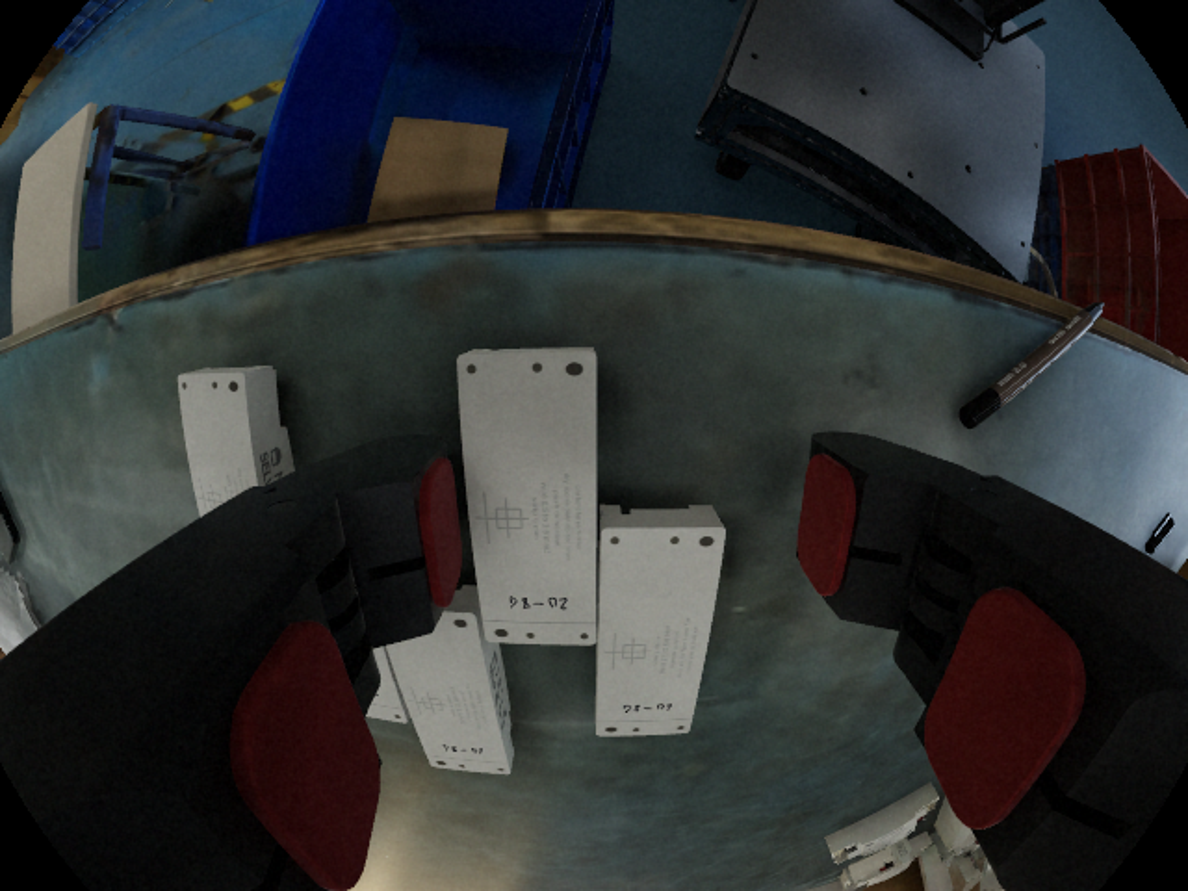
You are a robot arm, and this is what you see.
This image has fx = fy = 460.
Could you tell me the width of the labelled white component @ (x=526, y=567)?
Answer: I'd say 3.6 cm.
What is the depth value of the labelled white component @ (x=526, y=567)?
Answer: 13.2 cm, roughly.
